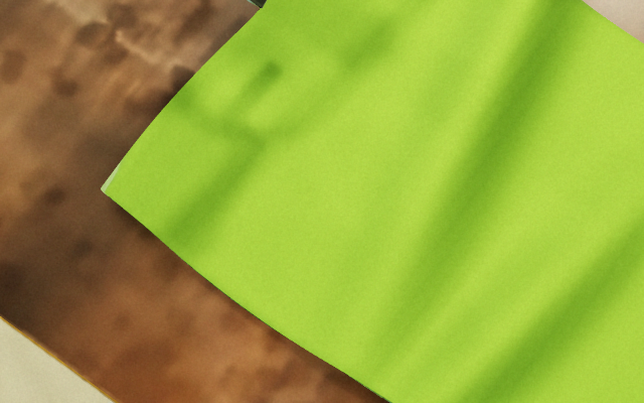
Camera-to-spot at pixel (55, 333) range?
Approx. 16.4 in

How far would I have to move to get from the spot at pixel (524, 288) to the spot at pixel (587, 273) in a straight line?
Approx. 0.9 in

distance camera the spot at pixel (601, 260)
Approx. 15.9 in

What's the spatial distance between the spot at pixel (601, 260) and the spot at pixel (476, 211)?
Approx. 1.9 in

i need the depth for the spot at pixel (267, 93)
Approx. 17.4 in

